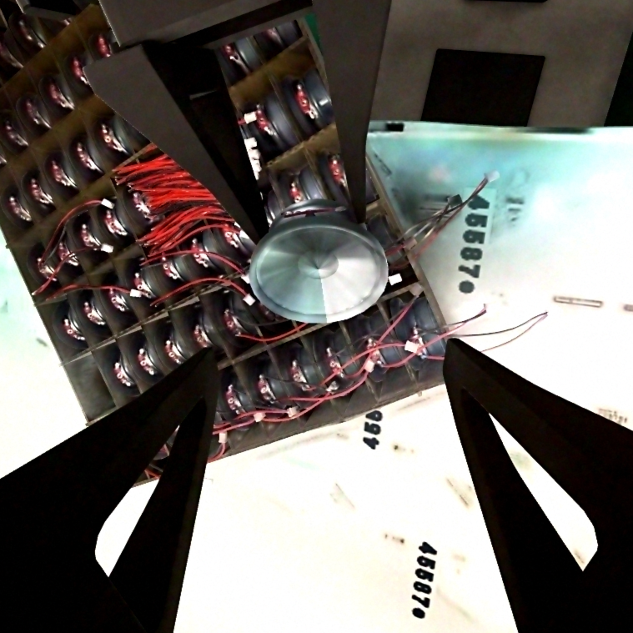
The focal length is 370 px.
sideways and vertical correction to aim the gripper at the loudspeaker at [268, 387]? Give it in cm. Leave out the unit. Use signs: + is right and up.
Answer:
[-4, -14]
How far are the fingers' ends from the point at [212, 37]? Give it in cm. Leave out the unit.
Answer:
12
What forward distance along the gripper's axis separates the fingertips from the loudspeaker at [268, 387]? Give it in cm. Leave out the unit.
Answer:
12
